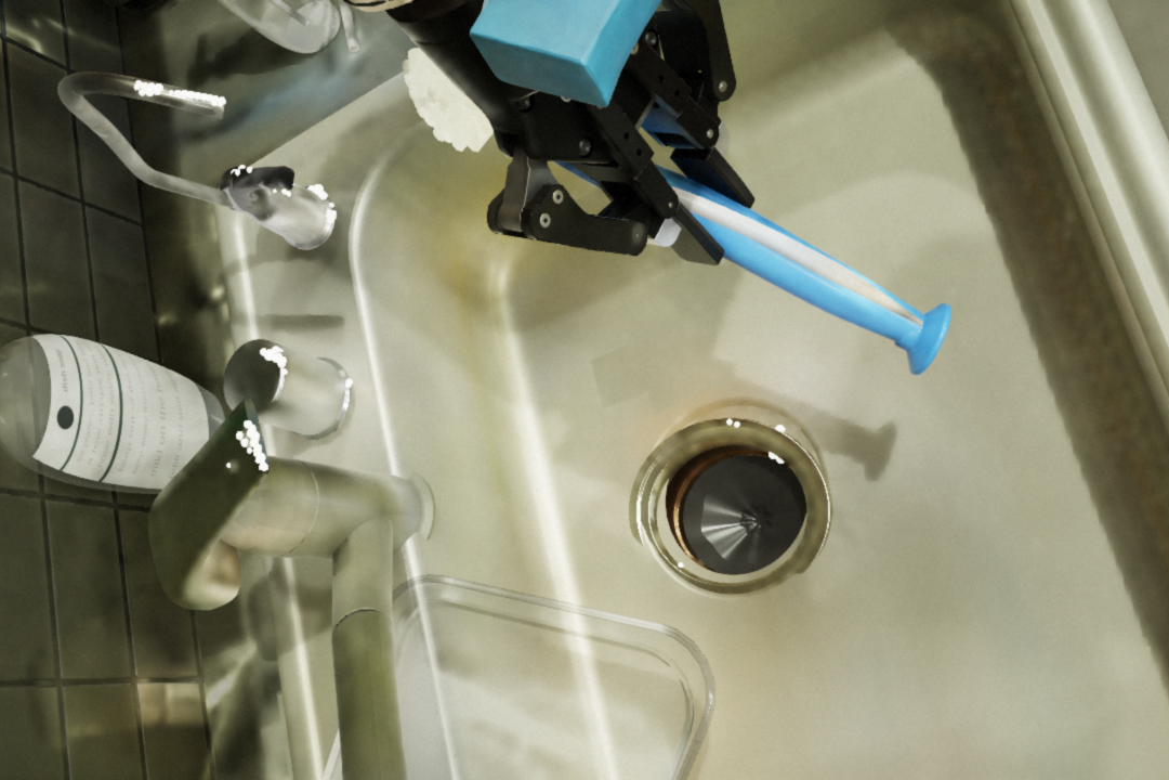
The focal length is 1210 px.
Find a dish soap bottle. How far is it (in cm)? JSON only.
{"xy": [46, 413], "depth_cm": 60.6}
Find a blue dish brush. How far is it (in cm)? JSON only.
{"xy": [771, 262], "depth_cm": 49.8}
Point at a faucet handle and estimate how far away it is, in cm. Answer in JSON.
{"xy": [182, 531], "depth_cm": 48.4}
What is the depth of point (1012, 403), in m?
0.632
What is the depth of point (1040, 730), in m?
0.597
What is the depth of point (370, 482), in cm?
61.5
